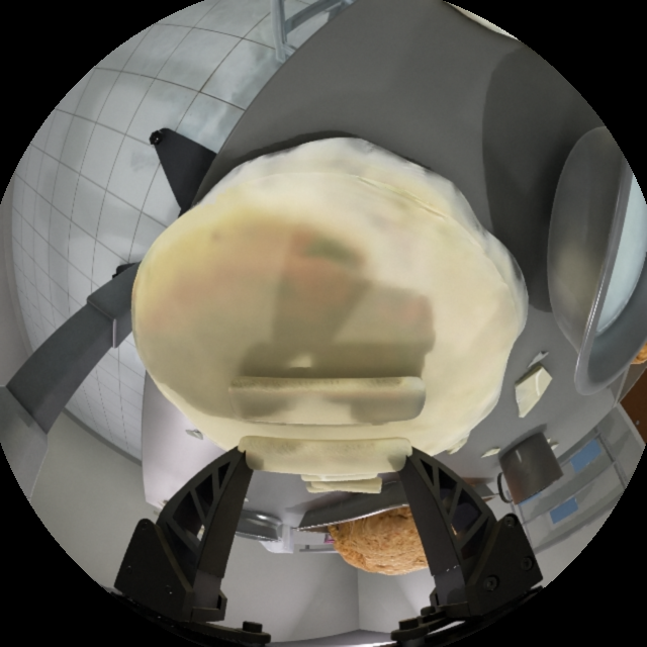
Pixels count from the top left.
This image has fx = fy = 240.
Under 90 millimetres from the camera, the steel mug @ (532, 455)?
=> No.
Depth comparison between the point at (353, 449) and the pale scrap @ (538, 376): which is farther?
=> The pale scrap @ (538, 376).
Find the distance between the pale roll @ (319, 452) and the camera.
=> 93 millimetres.
Which is farther from the spot the photo was taken from, the point at (240, 422) or the point at (186, 275)?
=> The point at (240, 422).
From this vantage point, how far off is the point at (216, 277)?
=> 74 millimetres.
